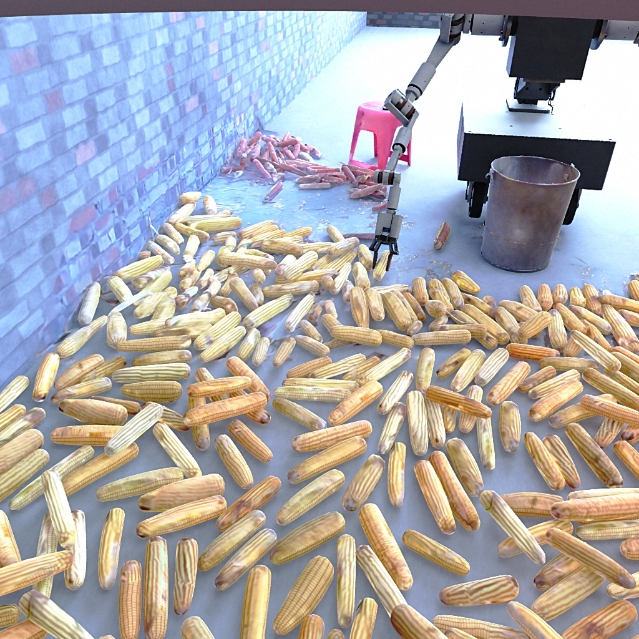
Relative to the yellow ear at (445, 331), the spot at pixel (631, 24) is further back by 1 ft.
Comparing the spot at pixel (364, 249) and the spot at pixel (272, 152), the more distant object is the spot at pixel (272, 152).
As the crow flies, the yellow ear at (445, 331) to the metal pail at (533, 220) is 2 ft.
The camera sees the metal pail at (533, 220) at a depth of 7 ft.
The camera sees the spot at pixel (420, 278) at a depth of 7 ft.
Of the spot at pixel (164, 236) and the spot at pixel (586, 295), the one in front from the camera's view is the spot at pixel (586, 295).
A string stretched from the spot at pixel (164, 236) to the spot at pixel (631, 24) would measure 6 ft.
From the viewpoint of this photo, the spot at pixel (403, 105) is 7 ft away.
